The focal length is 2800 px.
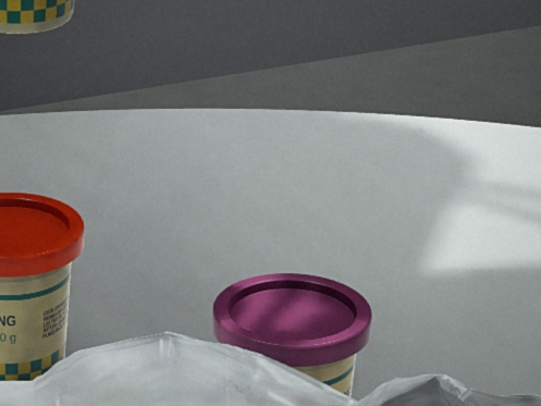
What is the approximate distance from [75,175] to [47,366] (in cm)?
17.1

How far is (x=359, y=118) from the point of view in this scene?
3.827 feet

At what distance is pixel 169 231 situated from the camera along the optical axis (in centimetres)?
106.4

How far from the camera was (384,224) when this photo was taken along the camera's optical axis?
1.076 m

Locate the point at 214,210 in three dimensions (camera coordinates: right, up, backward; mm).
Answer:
(-21, -3, -1082)

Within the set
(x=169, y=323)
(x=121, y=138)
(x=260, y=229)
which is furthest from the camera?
(x=121, y=138)

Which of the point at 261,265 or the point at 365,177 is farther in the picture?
the point at 365,177

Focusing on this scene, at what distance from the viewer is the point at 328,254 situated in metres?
1.052

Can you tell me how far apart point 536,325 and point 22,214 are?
0.628ft

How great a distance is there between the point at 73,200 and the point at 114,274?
0.211 feet

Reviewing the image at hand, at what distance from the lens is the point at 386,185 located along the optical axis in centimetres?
110.8

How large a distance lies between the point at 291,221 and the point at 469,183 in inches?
3.21

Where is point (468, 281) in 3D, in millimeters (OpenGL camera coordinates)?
(73, -29, -1036)

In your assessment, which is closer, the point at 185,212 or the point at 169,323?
the point at 169,323

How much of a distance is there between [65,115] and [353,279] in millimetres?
181

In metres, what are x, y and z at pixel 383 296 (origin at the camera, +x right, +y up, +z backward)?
(0.041, -0.034, -1.022)

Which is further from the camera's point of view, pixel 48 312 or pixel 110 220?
pixel 110 220

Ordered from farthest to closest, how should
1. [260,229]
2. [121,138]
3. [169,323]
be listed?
[121,138]
[260,229]
[169,323]

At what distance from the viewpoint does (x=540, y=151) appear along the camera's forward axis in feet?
3.747

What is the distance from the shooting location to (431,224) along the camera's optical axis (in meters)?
1.077

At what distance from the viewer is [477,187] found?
1.109 metres

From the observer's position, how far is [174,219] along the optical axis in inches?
42.27

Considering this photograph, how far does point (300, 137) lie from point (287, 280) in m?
0.242
